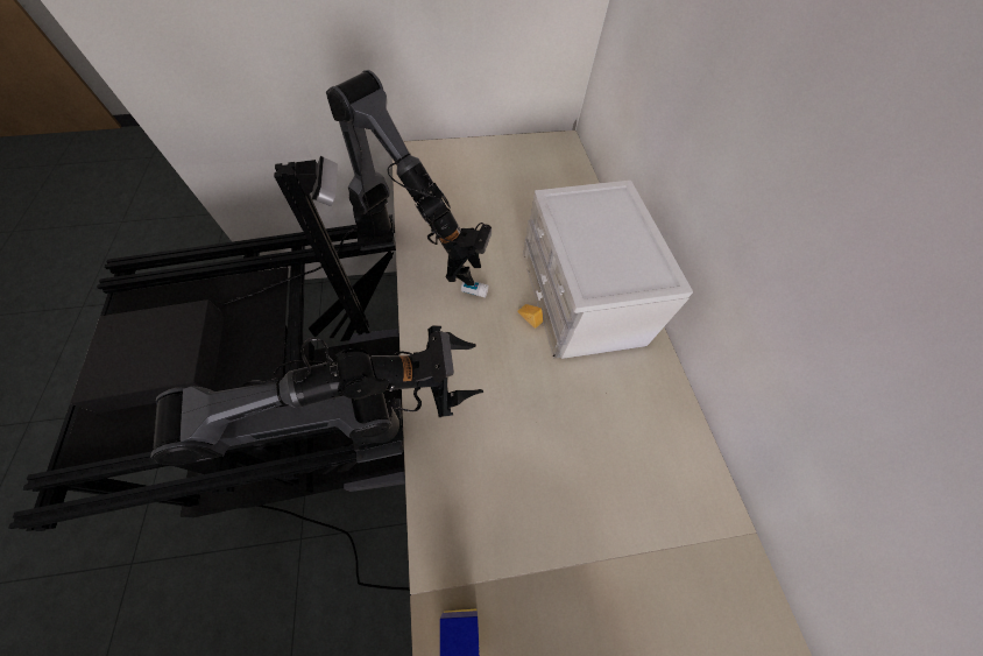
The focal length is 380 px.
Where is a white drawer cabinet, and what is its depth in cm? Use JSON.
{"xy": [615, 272], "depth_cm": 79.1}
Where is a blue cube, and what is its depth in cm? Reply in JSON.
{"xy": [460, 630], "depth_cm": 58.1}
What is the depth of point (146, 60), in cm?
108.6
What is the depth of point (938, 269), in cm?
43.5
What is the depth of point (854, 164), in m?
0.51
